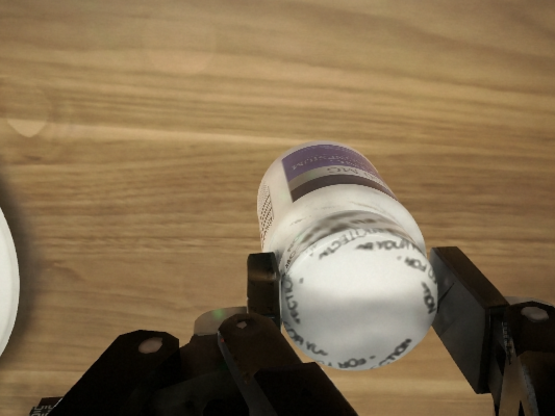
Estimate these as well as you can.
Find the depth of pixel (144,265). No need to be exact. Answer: 37 cm from the camera.
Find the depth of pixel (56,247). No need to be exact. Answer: 37 cm from the camera.
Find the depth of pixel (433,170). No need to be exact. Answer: 36 cm from the camera.
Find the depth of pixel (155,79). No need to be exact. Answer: 34 cm from the camera.
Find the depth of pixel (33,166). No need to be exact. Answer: 35 cm from the camera.
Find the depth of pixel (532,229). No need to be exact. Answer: 38 cm from the camera.
